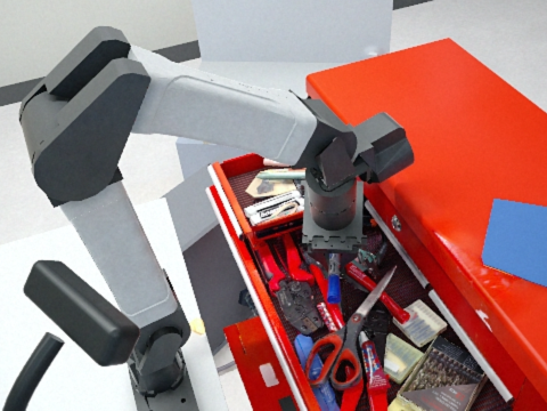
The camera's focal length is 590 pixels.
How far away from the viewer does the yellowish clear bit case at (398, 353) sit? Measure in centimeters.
around 73.1cm
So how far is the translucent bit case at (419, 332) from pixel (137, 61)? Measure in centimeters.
around 49.2cm
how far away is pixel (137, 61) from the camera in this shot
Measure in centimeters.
around 47.3cm
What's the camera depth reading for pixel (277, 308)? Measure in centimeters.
around 80.8cm
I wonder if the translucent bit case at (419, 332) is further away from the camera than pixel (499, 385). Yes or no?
yes
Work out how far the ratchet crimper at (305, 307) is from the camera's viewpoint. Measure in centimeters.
around 78.5cm
